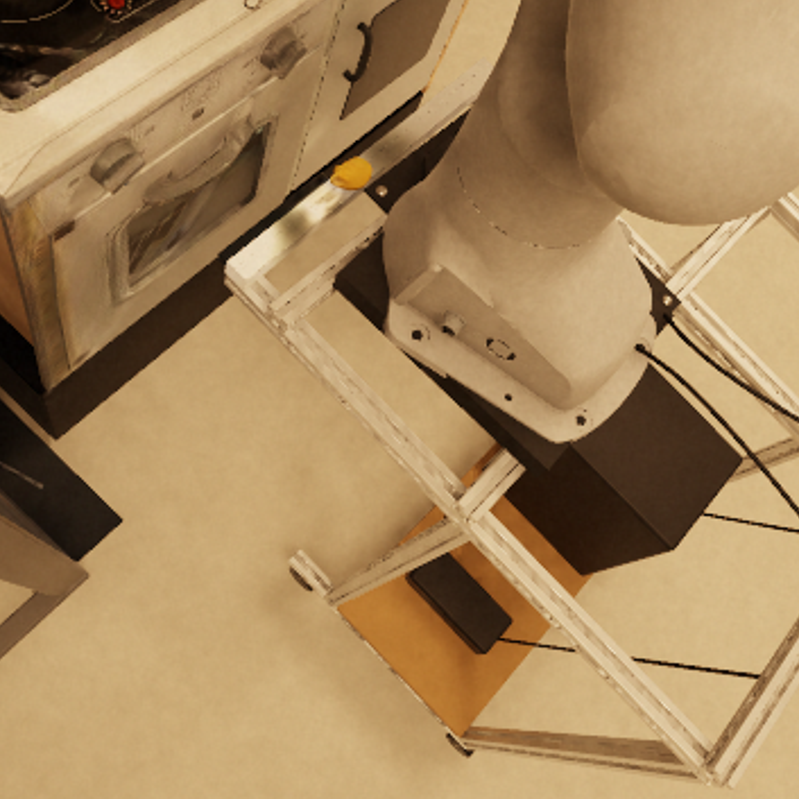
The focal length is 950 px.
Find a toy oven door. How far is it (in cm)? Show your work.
Location: (109, 288)
Edges: (54, 307), (309, 105)
Size in the image = √((309 - 54)² + (307 - 105)²) = 325 px
Real size ≈ 32.6 cm
Depth = focal length × real size / size in the image = 950 × 32.6 / 325 = 95.3 cm
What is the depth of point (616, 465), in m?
1.102
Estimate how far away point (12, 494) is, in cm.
120.3
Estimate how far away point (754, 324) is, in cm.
167.5
